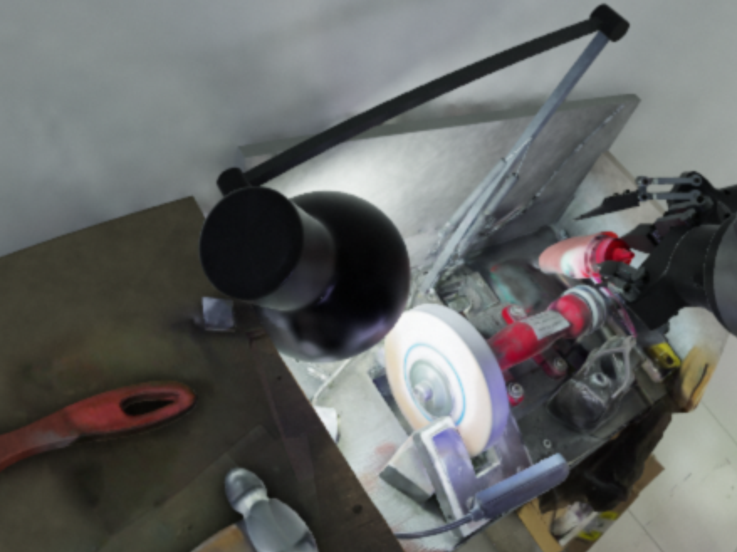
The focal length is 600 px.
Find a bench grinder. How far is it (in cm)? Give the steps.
Location: (440, 369)
Opposite edges: (410, 308), (481, 452)
Span in the image = √((481 - 410)² + (452 - 308)²) = 161 px
Real span ≈ 13.8 cm
Depth = focal length · real span / span in the image = 600 · 13.8 / 161 = 51.4 cm
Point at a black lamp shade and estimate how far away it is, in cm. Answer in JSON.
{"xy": [339, 255], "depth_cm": 35.7}
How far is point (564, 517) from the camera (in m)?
1.34
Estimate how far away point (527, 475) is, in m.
0.43
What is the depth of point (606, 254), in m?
0.45
